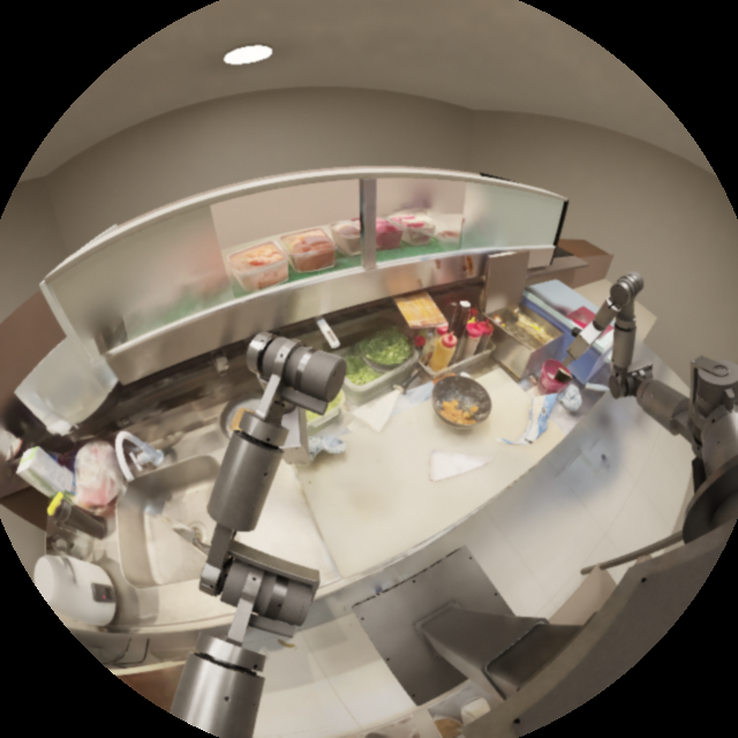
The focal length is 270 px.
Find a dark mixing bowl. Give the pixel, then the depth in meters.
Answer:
(458, 388), 0.779 meters

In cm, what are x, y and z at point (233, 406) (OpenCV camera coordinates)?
(-40.9, 11.3, 75.5)

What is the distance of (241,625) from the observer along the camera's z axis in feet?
0.650

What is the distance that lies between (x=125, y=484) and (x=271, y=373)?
755 mm

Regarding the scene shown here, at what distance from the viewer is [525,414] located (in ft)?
2.432

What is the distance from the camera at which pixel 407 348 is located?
0.807 metres

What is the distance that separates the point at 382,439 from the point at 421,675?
37.16 inches

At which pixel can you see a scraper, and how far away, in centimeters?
(379, 412), 75.3 centimeters

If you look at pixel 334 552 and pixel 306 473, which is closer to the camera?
pixel 334 552

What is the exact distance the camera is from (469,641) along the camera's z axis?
0.347m

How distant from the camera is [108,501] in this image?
1.589 feet

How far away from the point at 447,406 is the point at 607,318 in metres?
0.508

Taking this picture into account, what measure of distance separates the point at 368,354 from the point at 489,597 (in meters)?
1.045

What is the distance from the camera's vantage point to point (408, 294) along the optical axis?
0.777 metres

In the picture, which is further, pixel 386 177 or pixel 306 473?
pixel 306 473

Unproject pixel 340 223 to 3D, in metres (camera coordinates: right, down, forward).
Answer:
(-0.096, -0.497, 0.841)

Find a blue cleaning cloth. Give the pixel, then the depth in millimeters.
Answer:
(317,443), 620 millimeters

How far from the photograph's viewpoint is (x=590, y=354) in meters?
0.769

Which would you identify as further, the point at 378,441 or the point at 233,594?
the point at 378,441

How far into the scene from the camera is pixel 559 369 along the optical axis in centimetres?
77.0
